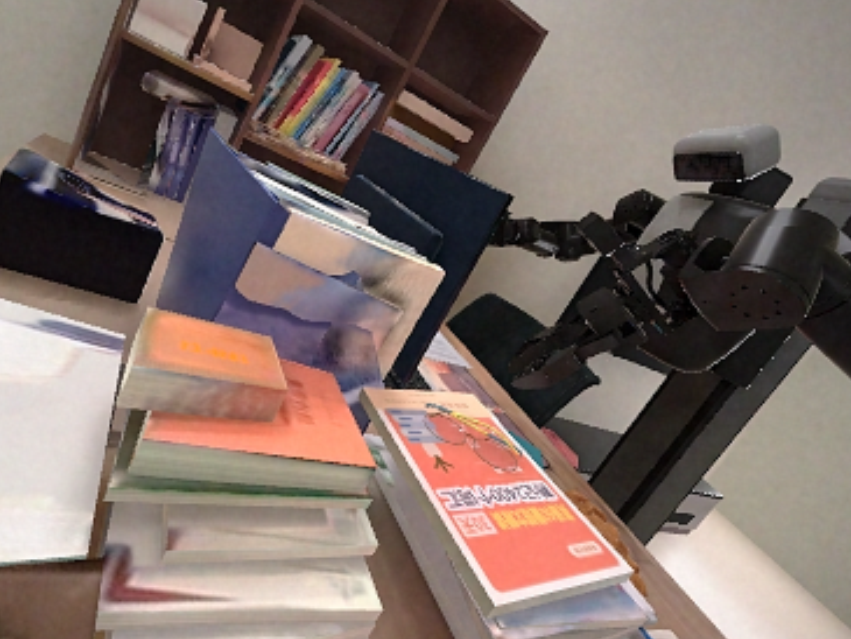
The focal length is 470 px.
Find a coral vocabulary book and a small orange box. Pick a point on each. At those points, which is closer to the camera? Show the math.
Coral vocabulary book: at (521, 539), depth ≈ 43.0 cm
Small orange box: at (192, 362), depth ≈ 34.8 cm
Comparison: 34.8 < 43.0
Answer: small orange box
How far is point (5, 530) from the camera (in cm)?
26.6
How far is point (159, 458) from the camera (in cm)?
32.1
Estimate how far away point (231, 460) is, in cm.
34.6
